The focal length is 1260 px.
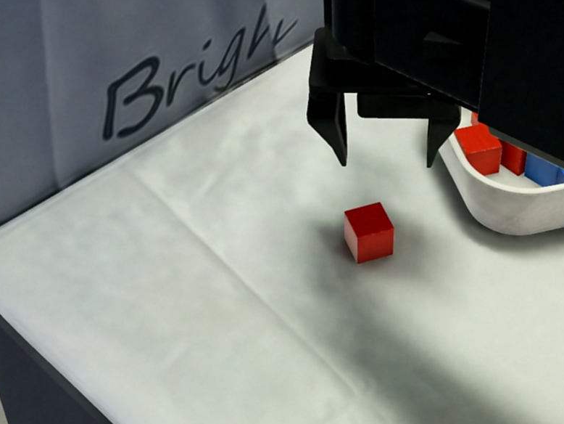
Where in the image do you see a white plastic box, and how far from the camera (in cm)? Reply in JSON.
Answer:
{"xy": [529, 202], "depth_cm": 97.6}

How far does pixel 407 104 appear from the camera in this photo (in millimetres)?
869

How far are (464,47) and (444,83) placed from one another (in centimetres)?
3.0

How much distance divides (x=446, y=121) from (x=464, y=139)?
0.586ft

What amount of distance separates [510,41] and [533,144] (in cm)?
5.3

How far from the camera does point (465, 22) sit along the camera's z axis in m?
0.675

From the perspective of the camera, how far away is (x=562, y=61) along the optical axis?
0.610 meters

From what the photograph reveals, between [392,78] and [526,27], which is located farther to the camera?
[392,78]

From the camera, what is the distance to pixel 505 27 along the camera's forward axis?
2.082 feet

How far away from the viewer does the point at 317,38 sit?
2.952 ft

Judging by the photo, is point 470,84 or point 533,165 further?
point 533,165

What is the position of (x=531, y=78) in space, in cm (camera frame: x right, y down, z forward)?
(12.4, -6.6, 62.9)

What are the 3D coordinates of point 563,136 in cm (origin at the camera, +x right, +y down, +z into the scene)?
(13.9, -3.7, 62.1)

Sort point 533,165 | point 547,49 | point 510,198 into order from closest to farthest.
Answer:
point 547,49, point 510,198, point 533,165

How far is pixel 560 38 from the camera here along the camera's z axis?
607mm

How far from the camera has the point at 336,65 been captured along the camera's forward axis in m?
0.877

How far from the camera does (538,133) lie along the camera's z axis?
0.634 metres

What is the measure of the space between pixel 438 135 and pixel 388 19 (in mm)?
179
